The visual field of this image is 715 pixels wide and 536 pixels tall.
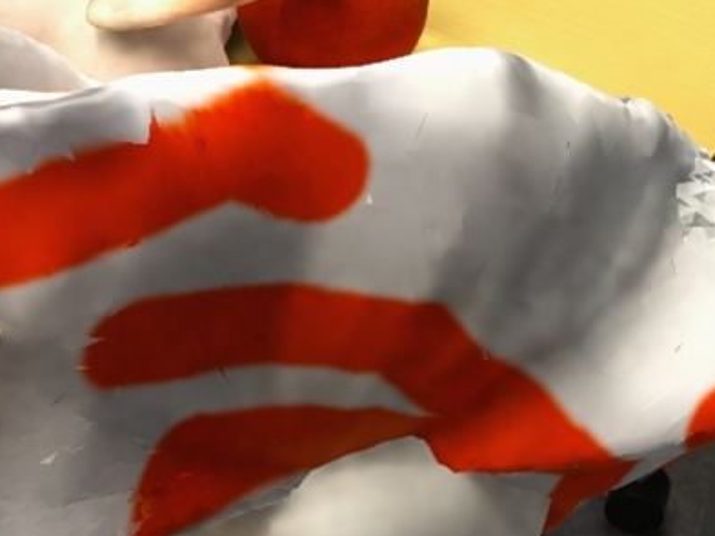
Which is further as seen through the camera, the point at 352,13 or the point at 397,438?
the point at 352,13

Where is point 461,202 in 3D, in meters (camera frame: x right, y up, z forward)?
(0.024, 0.015, 0.439)

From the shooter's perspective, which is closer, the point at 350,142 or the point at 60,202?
the point at 60,202

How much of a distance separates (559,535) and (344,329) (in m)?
1.423

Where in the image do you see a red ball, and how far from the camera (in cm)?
(290, 4), 67.3 cm

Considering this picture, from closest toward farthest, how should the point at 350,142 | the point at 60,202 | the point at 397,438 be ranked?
the point at 60,202, the point at 350,142, the point at 397,438

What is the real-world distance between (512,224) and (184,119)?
0.296 feet

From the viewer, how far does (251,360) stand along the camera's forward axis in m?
0.442

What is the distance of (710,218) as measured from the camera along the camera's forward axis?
495mm

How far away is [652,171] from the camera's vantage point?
1.559ft

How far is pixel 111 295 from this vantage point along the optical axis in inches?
16.01

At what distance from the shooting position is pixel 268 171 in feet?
1.366

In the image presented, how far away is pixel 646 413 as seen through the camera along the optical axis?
498 millimetres

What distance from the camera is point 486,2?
76.5 centimetres

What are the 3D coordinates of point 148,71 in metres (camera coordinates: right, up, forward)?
(-0.072, 0.068, 0.649)

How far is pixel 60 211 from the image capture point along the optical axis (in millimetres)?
393

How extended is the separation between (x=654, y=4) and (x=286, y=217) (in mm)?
382
